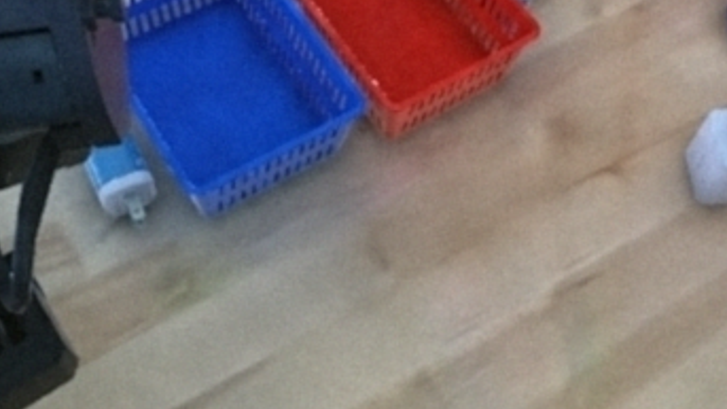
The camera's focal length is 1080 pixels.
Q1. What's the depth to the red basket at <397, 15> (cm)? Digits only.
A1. 68.3

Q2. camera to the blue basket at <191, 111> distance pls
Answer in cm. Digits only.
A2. 64.3

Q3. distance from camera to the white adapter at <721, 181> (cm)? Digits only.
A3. 60.8

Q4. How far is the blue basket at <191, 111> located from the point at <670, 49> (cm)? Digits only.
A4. 30.6

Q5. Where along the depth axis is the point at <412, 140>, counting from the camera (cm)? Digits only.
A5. 64.4

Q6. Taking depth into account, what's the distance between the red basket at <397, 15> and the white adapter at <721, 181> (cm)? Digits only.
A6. 22.5

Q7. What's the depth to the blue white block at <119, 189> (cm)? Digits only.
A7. 58.7

